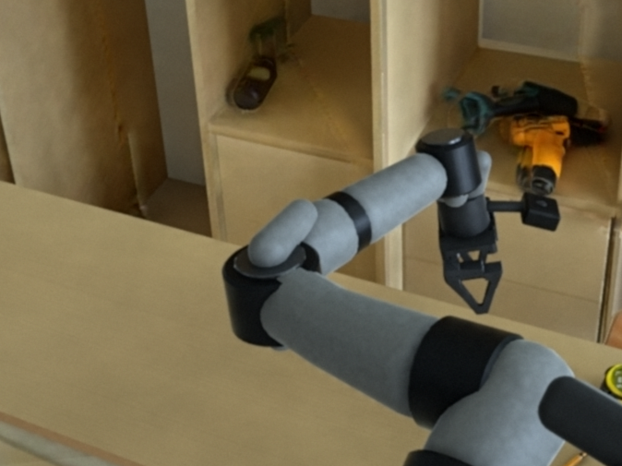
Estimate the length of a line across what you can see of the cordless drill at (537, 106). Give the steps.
Actual span ≈ 25.3 cm
Edge pixels: (449, 111), (591, 104)
Apparent span = √((591 − 449)² + (111 − 104)²) = 142 px
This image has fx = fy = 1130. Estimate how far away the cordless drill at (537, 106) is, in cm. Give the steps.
Distance from the camera = focal length × actual span ÷ apparent span = 1130 × 25.3 ÷ 142 = 201.3 cm
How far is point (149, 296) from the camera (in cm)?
155.7
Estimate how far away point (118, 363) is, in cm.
145.2
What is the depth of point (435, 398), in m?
0.82
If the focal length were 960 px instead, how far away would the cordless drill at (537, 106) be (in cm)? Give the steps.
Distance from the camera = focal length × actual span ÷ apparent span = 960 × 25.3 ÷ 142 = 171.0 cm
